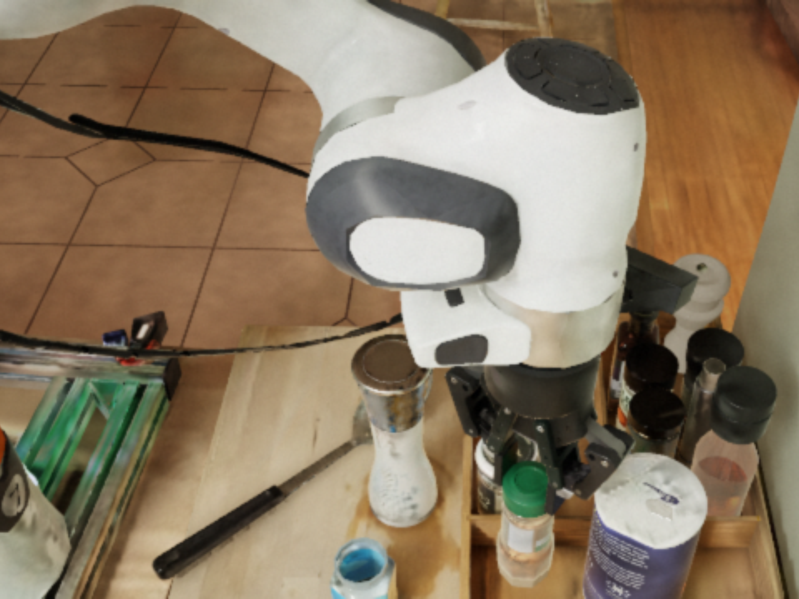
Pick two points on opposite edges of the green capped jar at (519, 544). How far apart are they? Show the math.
Real span ≈ 4.4 cm
Edges: (497, 542), (554, 549)
Span in the image = √((554 − 497)² + (549 − 542)²) = 57 px
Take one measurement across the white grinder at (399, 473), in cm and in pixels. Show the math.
Real span ≈ 5.6 cm
Edges: (369, 475), (432, 471)
Span in the image = √((432 − 369)² + (475 − 471)²) = 63 px
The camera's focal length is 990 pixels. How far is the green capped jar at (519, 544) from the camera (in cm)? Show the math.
Depth = focal length × real span / span in the image = 990 × 4.4 / 57 = 76.4 cm
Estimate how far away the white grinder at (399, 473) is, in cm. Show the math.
Depth = focal length × real span / span in the image = 990 × 5.6 / 63 = 88.0 cm
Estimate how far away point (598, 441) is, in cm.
64.7
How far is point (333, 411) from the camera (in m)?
0.995
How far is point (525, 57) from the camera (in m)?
0.488
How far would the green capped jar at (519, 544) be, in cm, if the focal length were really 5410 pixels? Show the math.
Depth = focal length × real span / span in the image = 5410 × 4.4 / 57 = 417.6 cm
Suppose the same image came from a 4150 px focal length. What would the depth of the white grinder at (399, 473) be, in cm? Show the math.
Depth = focal length × real span / span in the image = 4150 × 5.6 / 63 = 368.9 cm
